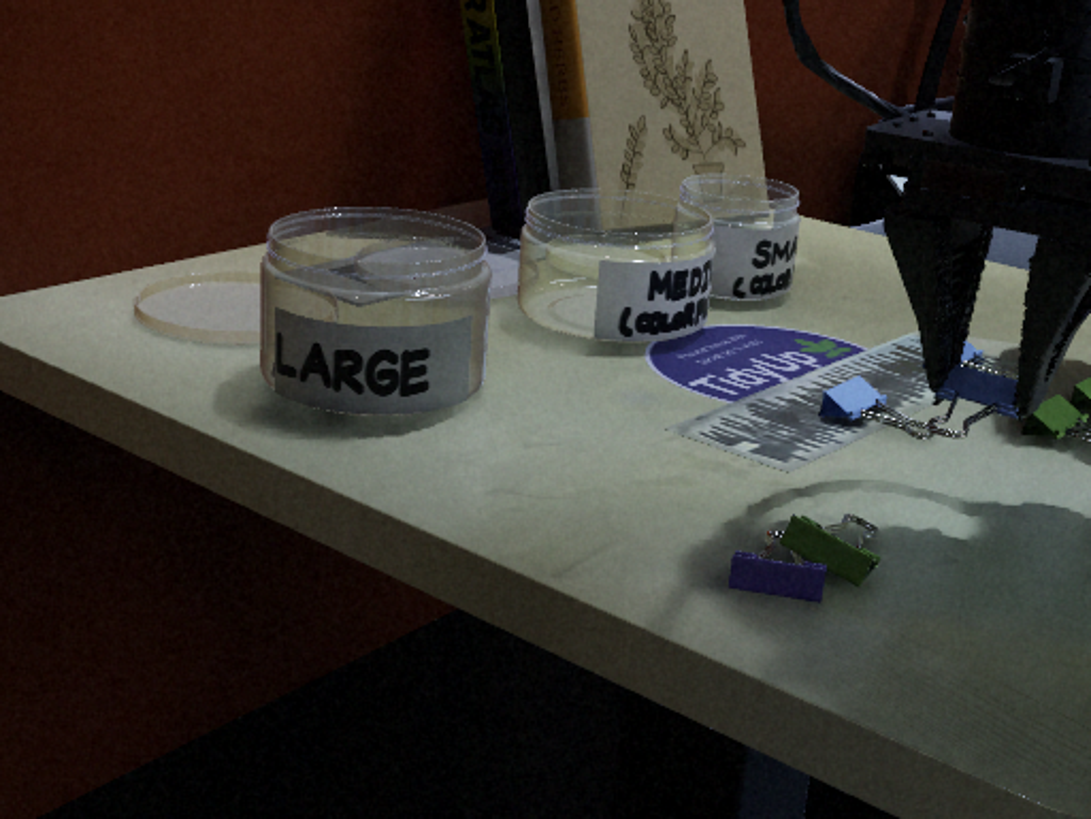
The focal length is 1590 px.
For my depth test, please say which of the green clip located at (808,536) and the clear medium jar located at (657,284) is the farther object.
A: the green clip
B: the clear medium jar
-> B
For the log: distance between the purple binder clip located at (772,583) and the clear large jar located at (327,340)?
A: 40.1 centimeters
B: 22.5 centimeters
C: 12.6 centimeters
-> B
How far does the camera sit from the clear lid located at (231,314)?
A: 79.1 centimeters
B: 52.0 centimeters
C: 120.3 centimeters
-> A
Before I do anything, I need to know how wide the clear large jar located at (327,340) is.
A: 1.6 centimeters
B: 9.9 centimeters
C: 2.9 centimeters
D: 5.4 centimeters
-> B
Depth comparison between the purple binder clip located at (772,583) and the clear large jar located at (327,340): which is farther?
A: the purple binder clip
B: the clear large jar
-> B
